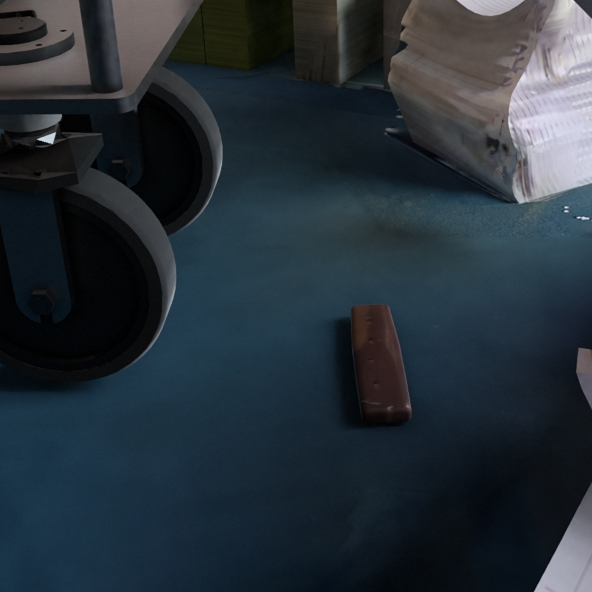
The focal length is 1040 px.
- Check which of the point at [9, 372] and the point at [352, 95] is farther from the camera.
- The point at [352, 95]
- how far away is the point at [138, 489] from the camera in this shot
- Approximately 765 mm
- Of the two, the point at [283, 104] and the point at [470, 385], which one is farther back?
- The point at [283, 104]
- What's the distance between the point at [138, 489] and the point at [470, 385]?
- Approximately 285 mm
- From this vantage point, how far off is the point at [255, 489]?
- Approximately 760 mm
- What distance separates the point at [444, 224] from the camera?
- Approximately 1112 mm
